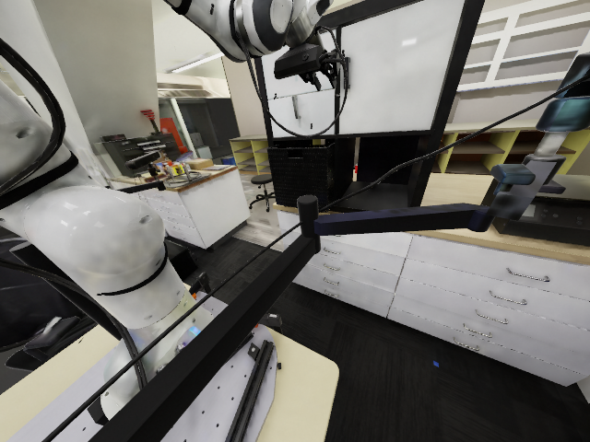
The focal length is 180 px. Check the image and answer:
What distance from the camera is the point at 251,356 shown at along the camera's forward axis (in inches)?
16.38

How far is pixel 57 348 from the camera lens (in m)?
0.848

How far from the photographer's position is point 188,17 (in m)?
0.339

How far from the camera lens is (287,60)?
0.442 meters

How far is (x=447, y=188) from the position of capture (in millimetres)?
1104

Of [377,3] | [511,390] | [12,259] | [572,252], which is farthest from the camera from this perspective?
[511,390]

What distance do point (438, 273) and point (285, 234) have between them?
0.995m

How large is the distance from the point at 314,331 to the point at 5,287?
5.050 ft

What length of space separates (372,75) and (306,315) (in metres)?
1.477

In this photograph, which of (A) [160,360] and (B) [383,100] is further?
(B) [383,100]

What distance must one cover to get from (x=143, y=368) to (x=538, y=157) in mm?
648

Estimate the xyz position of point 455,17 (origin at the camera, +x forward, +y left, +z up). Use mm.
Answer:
(484, -443, 563)

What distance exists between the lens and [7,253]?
29.42 inches

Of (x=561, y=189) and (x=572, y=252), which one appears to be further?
(x=572, y=252)

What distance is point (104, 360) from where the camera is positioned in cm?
46.5

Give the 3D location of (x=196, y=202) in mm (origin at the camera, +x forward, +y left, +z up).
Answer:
(1870, 1046, 201)

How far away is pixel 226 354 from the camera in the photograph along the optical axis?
0.125m
